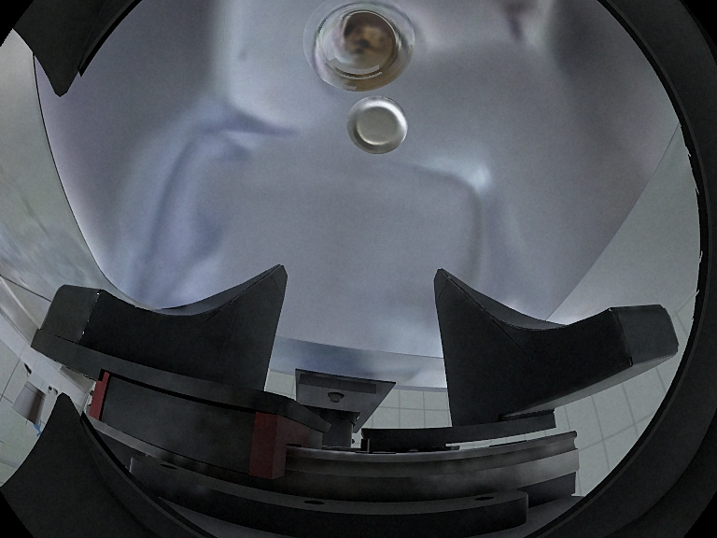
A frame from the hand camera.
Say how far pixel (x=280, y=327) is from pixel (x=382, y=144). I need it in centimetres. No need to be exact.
21 cm
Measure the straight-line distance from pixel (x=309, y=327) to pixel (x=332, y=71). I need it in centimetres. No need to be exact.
25 cm
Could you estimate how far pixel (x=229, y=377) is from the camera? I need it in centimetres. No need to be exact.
9 cm
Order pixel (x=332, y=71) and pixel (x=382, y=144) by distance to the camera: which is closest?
pixel (x=332, y=71)
